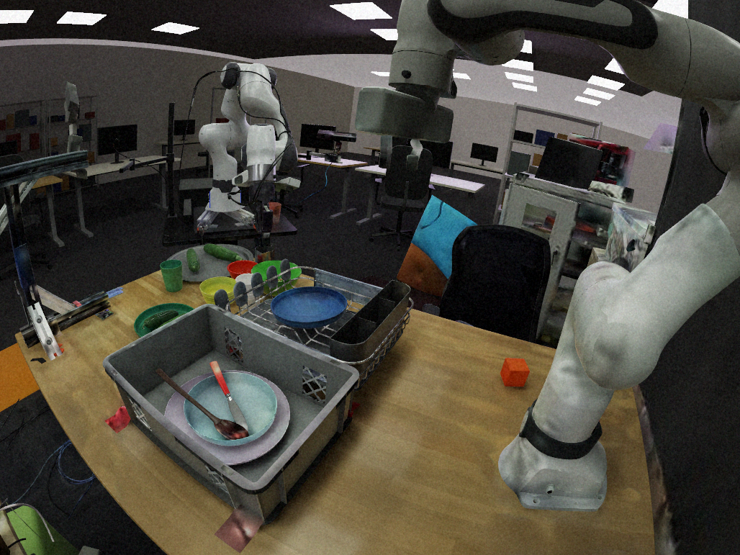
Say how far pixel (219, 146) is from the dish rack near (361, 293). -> Somewhere around 934 mm.
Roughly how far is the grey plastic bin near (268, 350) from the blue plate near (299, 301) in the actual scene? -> Around 226 mm, point to point.
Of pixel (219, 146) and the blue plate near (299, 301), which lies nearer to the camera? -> The blue plate near (299, 301).
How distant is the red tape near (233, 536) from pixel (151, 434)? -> Estimated: 249 mm.
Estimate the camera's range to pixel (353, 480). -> 521 mm.
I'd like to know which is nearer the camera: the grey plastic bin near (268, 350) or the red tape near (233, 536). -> The red tape is closer.
